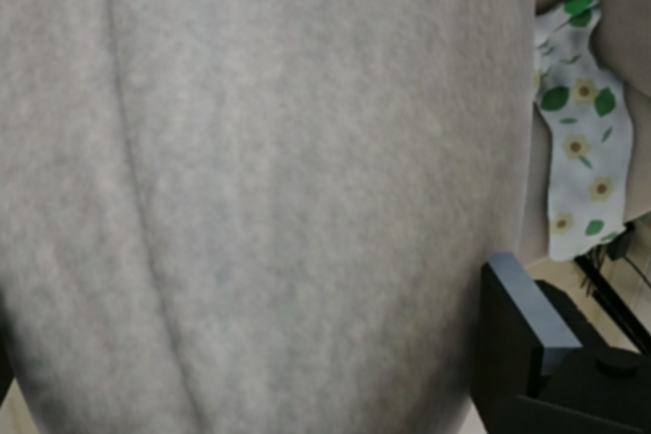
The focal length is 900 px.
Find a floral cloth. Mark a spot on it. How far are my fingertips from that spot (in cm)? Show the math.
Where the fingertips would meet: at (240, 299), depth: about 15.2 cm
Floral cloth: at (581, 127), depth: about 113.3 cm
Forward = object depth - fingertip depth = 113.3 - 15.2 = 98.1 cm
Right of the fingertips: about 38.5 cm
Down from the fingertips: about -11.7 cm
Distance = sqrt(forward^2 + right^2 + down^2) = sqrt(98.1^2 + 38.5^2 + (-11.7)^2) = 106.0 cm
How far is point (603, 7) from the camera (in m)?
1.072
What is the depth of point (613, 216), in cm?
116.3
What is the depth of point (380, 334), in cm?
11.3
